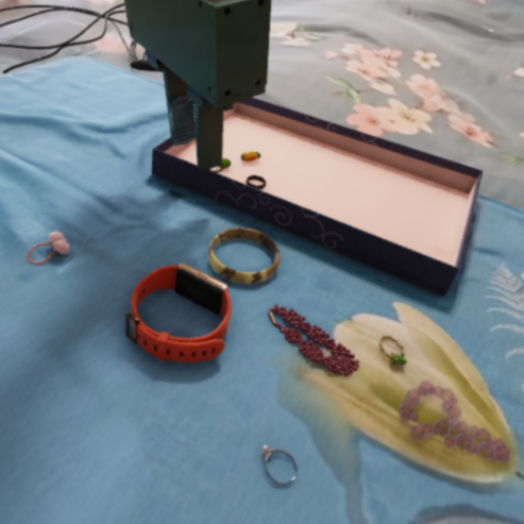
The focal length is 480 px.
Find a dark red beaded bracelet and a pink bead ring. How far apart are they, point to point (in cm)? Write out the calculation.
Dark red beaded bracelet: at (316, 352), depth ≈ 34.0 cm
Pink bead ring: at (53, 238), depth ≈ 39.0 cm
Gap across the image ≈ 21.8 cm
Depth gap = 39.0 − 34.0 = 5.0 cm
Distance = √(gap across the image² + depth gap²) = √(21.8² + 5.0²) = 22.4 cm
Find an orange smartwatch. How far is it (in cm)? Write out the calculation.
Position in the image: (218, 303)
Edges: (131, 297), (226, 331)
Span in pixels = √((226 − 131)² + (331 − 297)²) = 101 px
Real span ≈ 7.1 cm
Distance from the camera = focal length × real span ÷ span in pixels = 480 × 7.1 ÷ 101 = 33.7 cm
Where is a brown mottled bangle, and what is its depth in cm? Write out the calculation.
Position in the image: (233, 273)
Edges: (208, 255), (279, 255)
Span in pixels = 279 − 208 = 71 px
Real span ≈ 6.1 cm
Distance from the camera = focal length × real span ÷ span in pixels = 480 × 6.1 ÷ 71 = 41.2 cm
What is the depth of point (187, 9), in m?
0.32
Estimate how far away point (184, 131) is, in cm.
46.5
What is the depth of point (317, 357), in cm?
33.8
